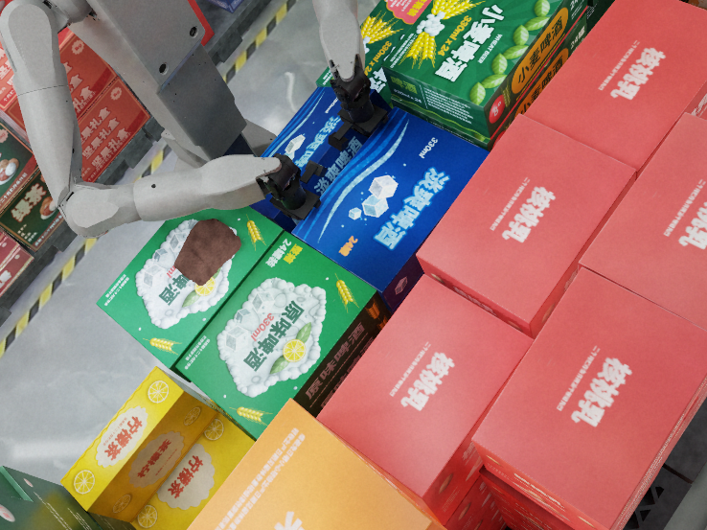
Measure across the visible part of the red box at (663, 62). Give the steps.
True span ≈ 35.9 cm
Edges: (595, 149), (706, 10)
Span in the image = √((706 - 595)² + (149 - 10)²) = 178 px
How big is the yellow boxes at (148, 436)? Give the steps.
True span ≈ 40.7 cm
Edges: (88, 511), (189, 387)
Span in the image = √((189 - 88)² + (511 - 387)²) = 160 px
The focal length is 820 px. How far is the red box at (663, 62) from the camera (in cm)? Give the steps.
Depth = focal length · true span / span in the image = 820 · 35.9 / 178 = 165.4 cm
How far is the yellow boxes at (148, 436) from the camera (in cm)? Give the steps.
Depth = focal length · true span / span in the image = 820 · 40.7 / 160 = 208.6 cm
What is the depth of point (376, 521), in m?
1.270
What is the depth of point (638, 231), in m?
1.425
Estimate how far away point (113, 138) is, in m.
3.373
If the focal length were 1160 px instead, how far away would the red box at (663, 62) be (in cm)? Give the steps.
Depth = focal length · true span / span in the image = 1160 · 35.9 / 178 = 234.0 cm
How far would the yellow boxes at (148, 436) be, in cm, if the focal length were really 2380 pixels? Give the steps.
Depth = focal length · true span / span in the image = 2380 · 40.7 / 160 = 605.4 cm
